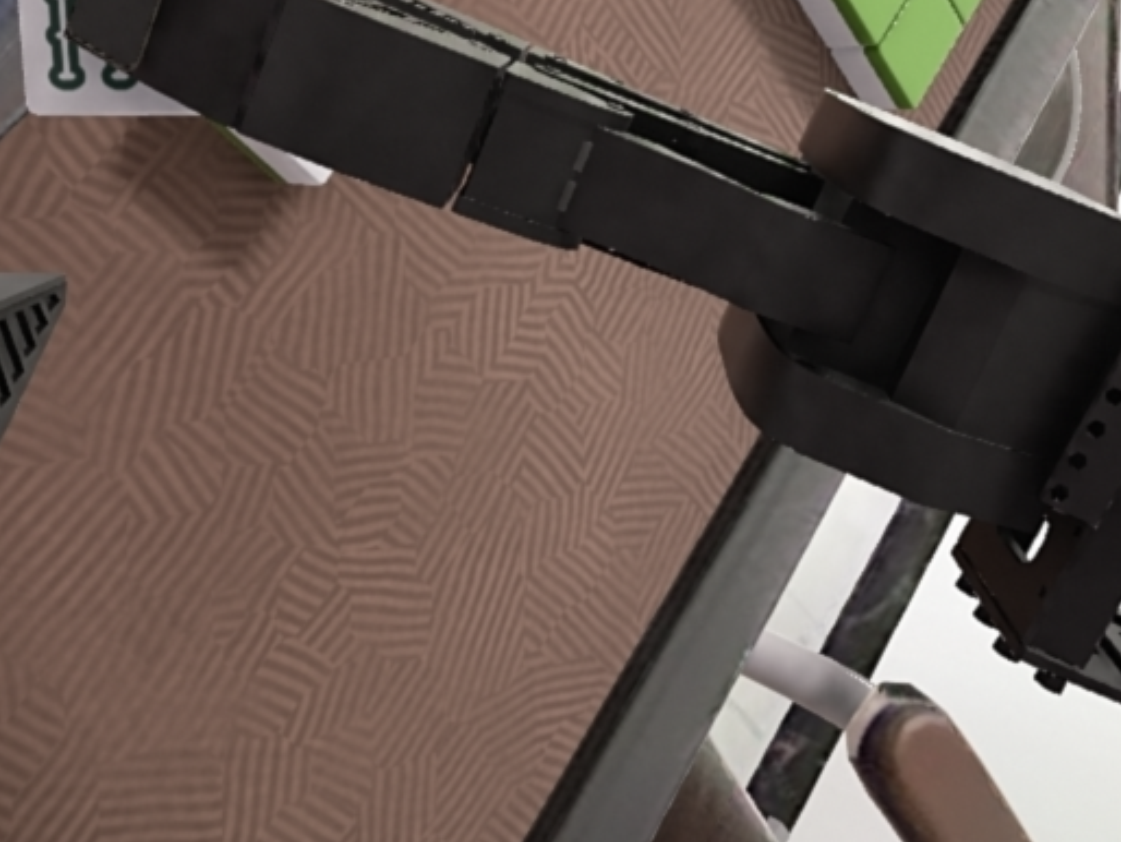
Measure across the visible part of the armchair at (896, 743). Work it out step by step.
Actual size ≈ 6.5 cm
Edges: (859, 779), (938, 704)
Apparent size = sqrt((938 - 859)^2 + (779 - 704)^2) = 109 px
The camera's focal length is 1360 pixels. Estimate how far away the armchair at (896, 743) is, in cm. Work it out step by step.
Depth = focal length * actual size / apparent size = 1360 * 6.5 / 109 = 81.1 cm
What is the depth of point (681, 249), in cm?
21.9
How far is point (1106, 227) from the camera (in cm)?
21.1
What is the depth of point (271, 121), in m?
0.210
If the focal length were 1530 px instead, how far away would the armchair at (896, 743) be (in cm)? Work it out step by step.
Depth = focal length * actual size / apparent size = 1530 * 6.5 / 109 = 91.2 cm
